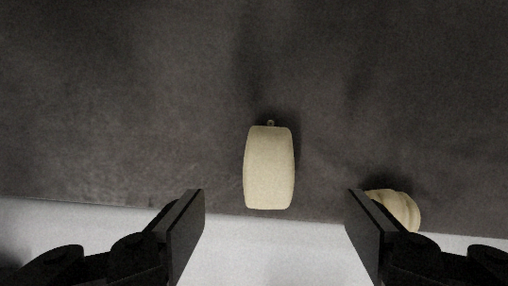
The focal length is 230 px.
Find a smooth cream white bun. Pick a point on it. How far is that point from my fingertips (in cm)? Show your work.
Where the fingertips would meet: at (274, 206), depth ~ 11.7 cm
Smooth cream white bun: at (267, 153), depth ~ 15.7 cm
Ahead = object depth - fingertip depth = 15.7 - 11.7 = 4.0 cm
Right of the fingertips ~ -0.4 cm
Down from the fingertips ~ -2.0 cm
Straight-line distance = sqrt(ahead**2 + right**2 + down**2) = sqrt(4.0**2 + (-0.4)**2 + (-2.0)**2) = 4.5 cm
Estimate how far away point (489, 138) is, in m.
0.198
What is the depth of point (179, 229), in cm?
8.5
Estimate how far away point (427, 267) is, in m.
0.061
